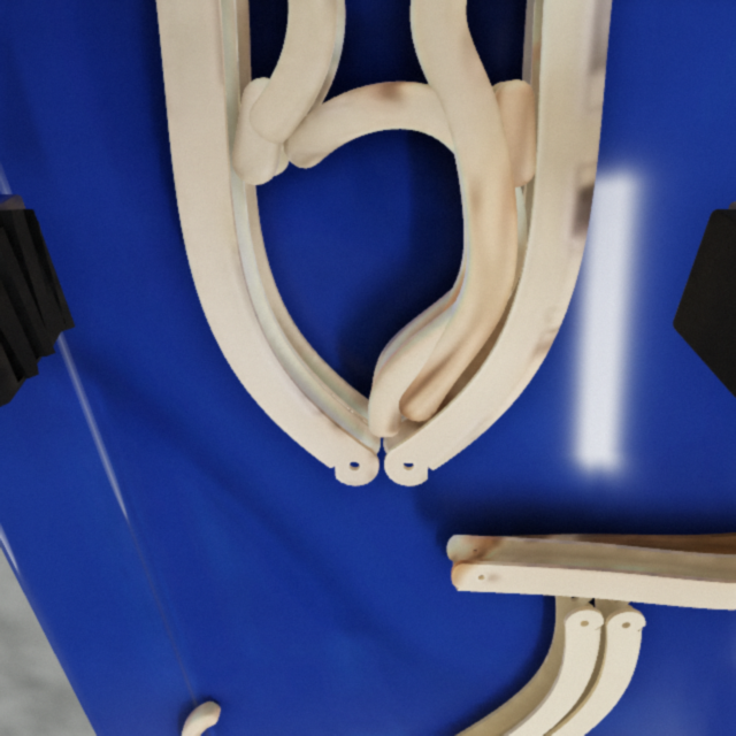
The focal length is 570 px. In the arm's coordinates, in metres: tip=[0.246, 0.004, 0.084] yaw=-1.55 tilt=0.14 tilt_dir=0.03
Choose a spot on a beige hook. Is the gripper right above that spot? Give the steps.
Beige hook: pixel (202, 715)
Going straight down, the gripper lands at: (374, 218)
Error right in the picture ≈ -0.052 m
Error up in the picture ≈ -0.155 m
Picture right, in the arm's axes = (cos(yaw), sin(yaw)) = (cos(-1.55), sin(-1.55)) = (0.021, -1.000)
Picture up, in the arm's axes = (-sin(yaw), cos(yaw)) = (1.000, 0.021)
Move = error right × picture right + error up × picture up = -0.052 × (0.021, -1.000) + (-0.155) × (1.000, 0.021) = (-0.156, 0.049) m
Goal = tip + move = (0.246, 0.004) + (-0.156, 0.049) = (0.090, 0.053) m
Distance to move = √((-0.156)² + 0.049²) = 0.164 m
Lined up (within 0.02 m)? 0.164 ≥ 0.02, so no
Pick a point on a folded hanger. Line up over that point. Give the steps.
Folded hanger: pixel (520, 321)
Going straight down, the gripper lands at: (374, 218)
Error right in the picture ≈ 0.027 m
Error up in the picture ≈ -0.014 m
Picture right, in the arm's axes = (cos(yaw), sin(yaw)) = (cos(-1.55), sin(-1.55)) = (0.021, -1.000)
Picture up, in the arm's axes = (-sin(yaw), cos(yaw)) = (1.000, 0.021)
Move = error right × picture right + error up × picture up = 0.027 × (0.021, -1.000) + (-0.014) × (1.000, 0.021) = (-0.013, -0.027) m
Goal = tip + move = (0.246, 0.004) + (-0.013, -0.027) = (0.233, -0.023) m
Distance to move = √((-0.013)² + (-0.027)²) = 0.030 m
Lined up before the move (within 0.02 m)? 0.030 ≥ 0.02, so no
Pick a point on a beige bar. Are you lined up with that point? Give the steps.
Beige bar: pixel (551, 569)
Going straight down, the gripper lands at: (374, 218)
Error right in the picture ≈ 0.042 m
Error up in the picture ≈ -0.076 m
Picture right, in the arm's axes = (cos(yaw), sin(yaw)) = (cos(-1.55), sin(-1.55)) = (0.021, -1.000)
Picture up, in the arm's axes = (-sin(yaw), cos(yaw)) = (1.000, 0.021)
Move = error right × picture right + error up × picture up = 0.042 × (0.021, -1.000) + (-0.076) × (1.000, 0.021) = (-0.075, -0.044) m
Goal = tip + move = (0.246, 0.004) + (-0.075, -0.044) = (0.171, -0.040) m
Distance to move = √((-0.075)² + (-0.044)²) = 0.087 m
Lined up (within 0.02 m)? 0.087 ≥ 0.02, so no
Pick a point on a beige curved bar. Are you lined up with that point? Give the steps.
Beige curved bar: pixel (554, 690)
Going straight down, the gripper lands at: (374, 218)
Error right in the picture ≈ 0.055 m
Error up in the picture ≈ -0.133 m
Picture right, in the arm's axes = (cos(yaw), sin(yaw)) = (cos(-1.55), sin(-1.55)) = (0.021, -1.000)
Picture up, in the arm's axes = (-sin(yaw), cos(yaw)) = (1.000, 0.021)
Move = error right × picture right + error up × picture up = 0.055 × (0.021, -1.000) + (-0.133) × (1.000, 0.021) = (-0.132, -0.058) m
Goal = tip + move = (0.246, 0.004) + (-0.132, -0.058) = (0.114, -0.054) m
Distance to move = √((-0.132)² + (-0.058)²) = 0.144 m
Lined up (within 0.02 m)? 0.144 ≥ 0.02, so no
